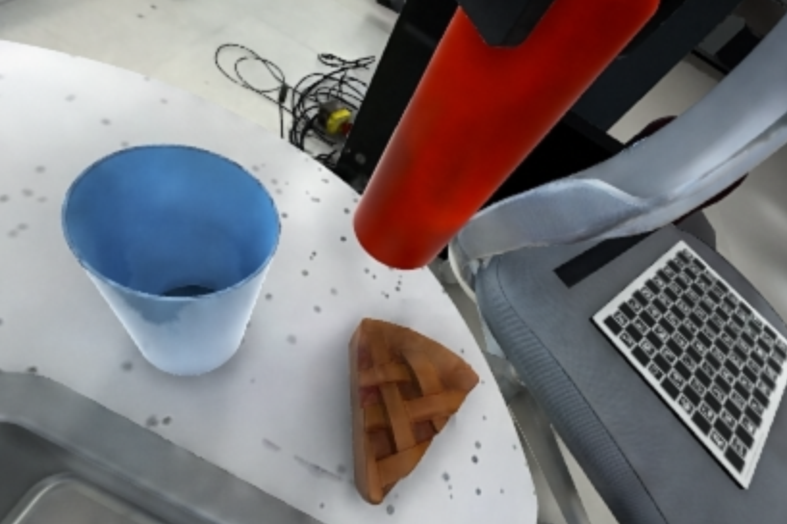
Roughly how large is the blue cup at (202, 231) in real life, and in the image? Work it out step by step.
Physical size ≈ 4.8 cm
Endpoints: (105, 299), (265, 189)
Apparent size = √((265 − 105)² + (299 − 189)²) = 194 px
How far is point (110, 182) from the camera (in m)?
0.093
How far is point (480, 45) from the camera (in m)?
0.077
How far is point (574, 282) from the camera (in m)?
0.418
